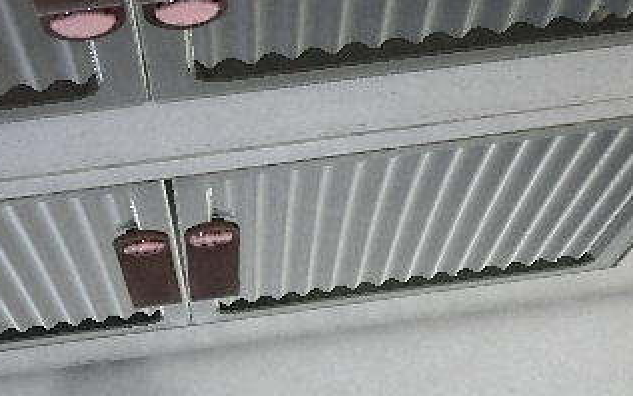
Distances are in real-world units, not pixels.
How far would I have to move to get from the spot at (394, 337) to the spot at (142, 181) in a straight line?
0.274 m.

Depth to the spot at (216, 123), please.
0.427 m.

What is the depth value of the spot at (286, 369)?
0.702 m.

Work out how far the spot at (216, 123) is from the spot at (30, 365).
0.294 m.

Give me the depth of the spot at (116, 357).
0.693 m.

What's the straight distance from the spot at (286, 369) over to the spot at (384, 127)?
0.273 m.

